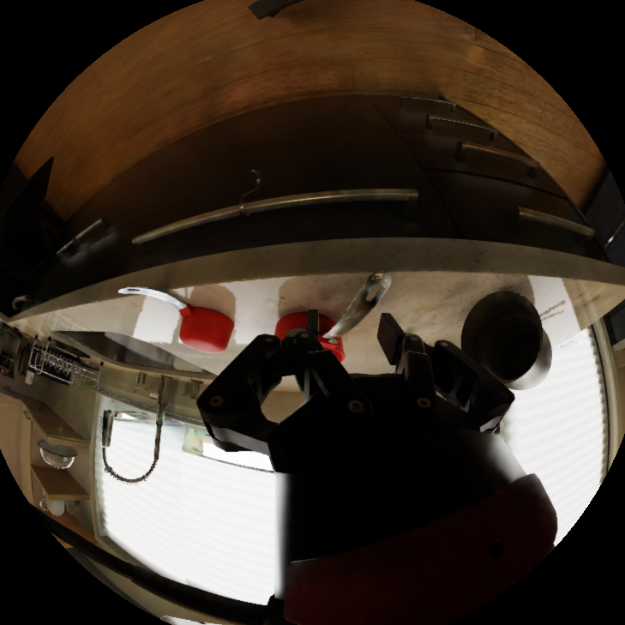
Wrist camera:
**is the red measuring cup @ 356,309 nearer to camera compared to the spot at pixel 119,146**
yes

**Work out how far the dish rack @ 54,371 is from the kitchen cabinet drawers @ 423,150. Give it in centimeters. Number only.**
169.7

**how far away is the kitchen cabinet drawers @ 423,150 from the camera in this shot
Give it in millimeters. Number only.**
272

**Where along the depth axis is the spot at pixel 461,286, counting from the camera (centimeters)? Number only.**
16.3

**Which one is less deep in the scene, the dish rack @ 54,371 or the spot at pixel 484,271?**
spot at pixel 484,271

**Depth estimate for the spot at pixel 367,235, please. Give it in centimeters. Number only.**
19.4

